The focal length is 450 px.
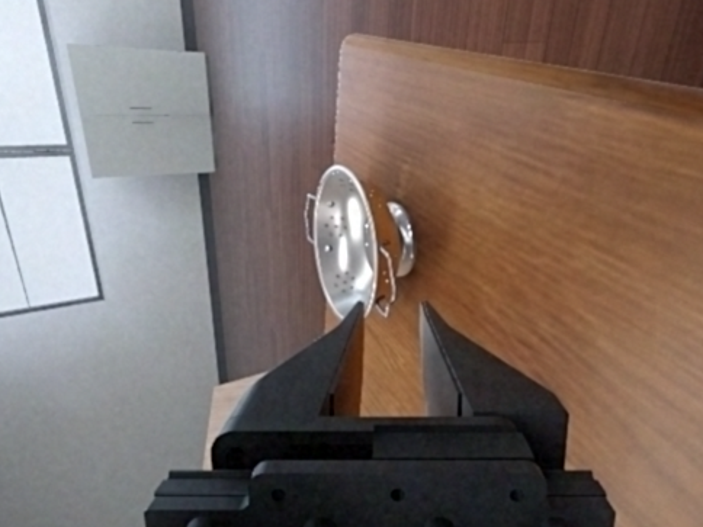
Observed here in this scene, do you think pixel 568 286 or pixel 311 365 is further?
pixel 568 286

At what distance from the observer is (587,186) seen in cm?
16.1

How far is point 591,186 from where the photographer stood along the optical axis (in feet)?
0.523

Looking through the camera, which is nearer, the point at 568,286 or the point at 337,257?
the point at 568,286

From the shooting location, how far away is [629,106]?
142 millimetres

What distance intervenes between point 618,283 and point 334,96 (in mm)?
1688

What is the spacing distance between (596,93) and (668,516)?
15.4 centimetres

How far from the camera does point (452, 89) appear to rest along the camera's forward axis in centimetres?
21.9

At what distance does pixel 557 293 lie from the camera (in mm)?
182

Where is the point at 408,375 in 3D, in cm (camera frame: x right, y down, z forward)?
(4.0, 7.6, 30.4)

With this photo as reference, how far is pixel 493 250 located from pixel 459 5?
1049 millimetres

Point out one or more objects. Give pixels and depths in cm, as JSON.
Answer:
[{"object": "silver metal colander", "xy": [381, 230], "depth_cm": 23.8}]

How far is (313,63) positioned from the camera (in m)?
1.835

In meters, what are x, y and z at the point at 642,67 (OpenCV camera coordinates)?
(0.480, -0.323, 0.691)

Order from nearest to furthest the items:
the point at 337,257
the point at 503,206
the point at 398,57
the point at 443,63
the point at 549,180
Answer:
1. the point at 549,180
2. the point at 503,206
3. the point at 443,63
4. the point at 398,57
5. the point at 337,257

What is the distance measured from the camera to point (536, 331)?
195 mm

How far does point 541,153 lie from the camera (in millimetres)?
177

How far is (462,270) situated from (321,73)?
1729 mm
